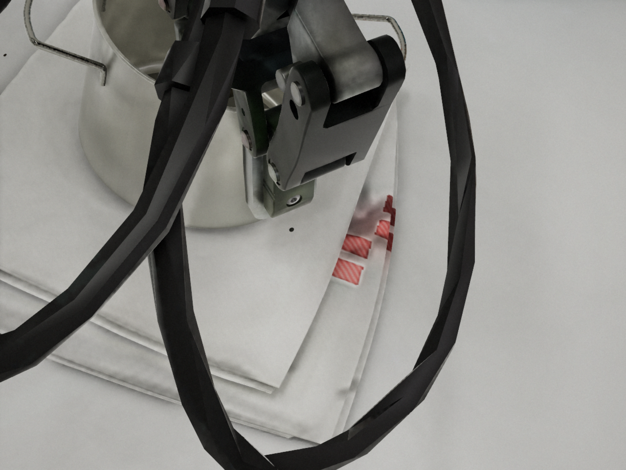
- the surface at column 318, row 40–the surface at column 7, row 401 distance: 169 millimetres
- the surface at column 343, row 392 camera depth: 379 millimetres
- Distance (the surface at column 343, row 392, the surface at column 219, row 79): 258 millimetres
- Euclidean distance the surface at column 414, row 241 to the surface at column 280, row 170: 159 millimetres
- the surface at column 318, row 40 camera depth: 251 millimetres
- closer one (the surface at column 219, row 79, the surface at column 588, row 428): The surface at column 219, row 79
